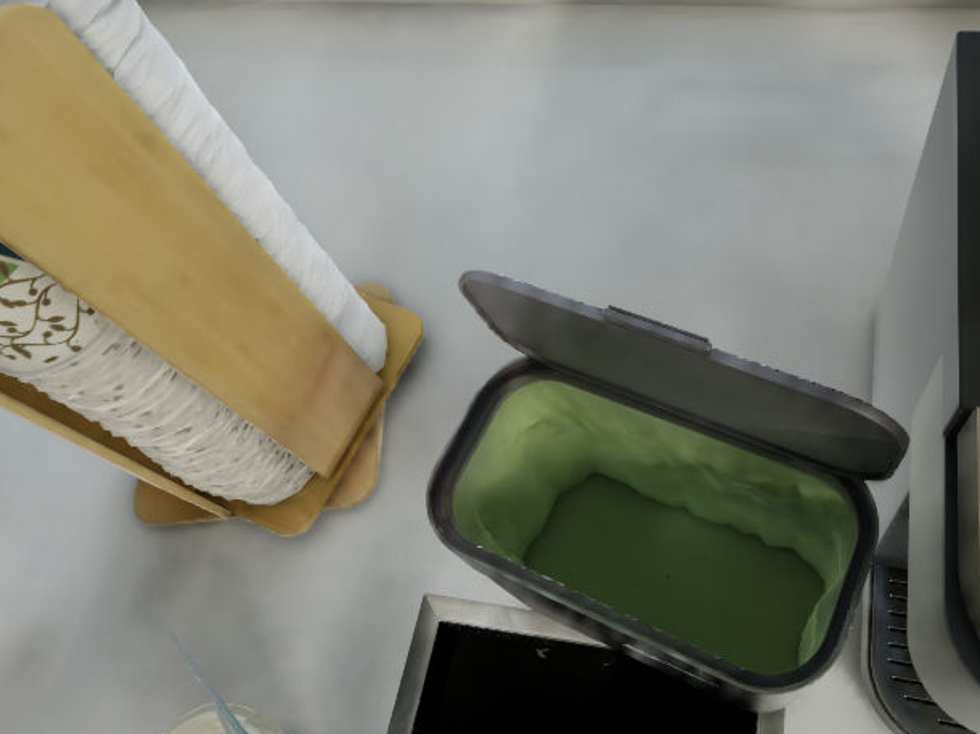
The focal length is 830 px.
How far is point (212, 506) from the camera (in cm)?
68.1
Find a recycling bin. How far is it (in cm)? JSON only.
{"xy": [694, 485], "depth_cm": 60.4}
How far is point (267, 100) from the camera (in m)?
0.987
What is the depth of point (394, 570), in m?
0.687
